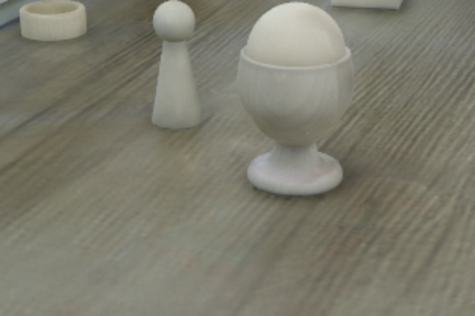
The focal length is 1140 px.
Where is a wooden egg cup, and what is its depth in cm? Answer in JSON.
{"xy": [307, 94], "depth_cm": 45.4}
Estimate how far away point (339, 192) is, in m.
0.482
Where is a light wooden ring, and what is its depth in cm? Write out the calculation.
Pixel: (58, 25)
Endpoints: (19, 20), (86, 20)
Span in pixels = 86 − 19 = 67 px
Physical span ≈ 4.0 cm
Depth = focal length × physical span / span in pixels = 1140 × 4.0 / 67 = 68.1 cm
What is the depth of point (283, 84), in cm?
45.4
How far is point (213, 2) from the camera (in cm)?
77.4
